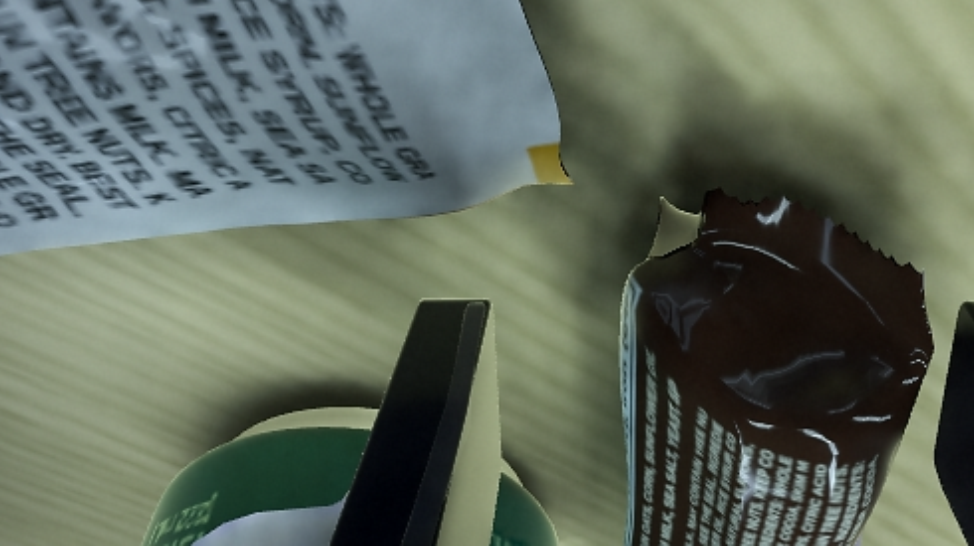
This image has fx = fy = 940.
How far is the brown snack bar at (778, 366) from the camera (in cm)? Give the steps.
True size ≈ 3.3 cm
Edges: (620, 366), (928, 366)
Size in the image = 928 − 620 = 308 px
Distance = focal length × true size / size in the image = 940 × 3.3 / 308 = 10.1 cm
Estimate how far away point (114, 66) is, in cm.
6.3
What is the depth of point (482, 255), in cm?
10.9
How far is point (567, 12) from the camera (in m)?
0.09
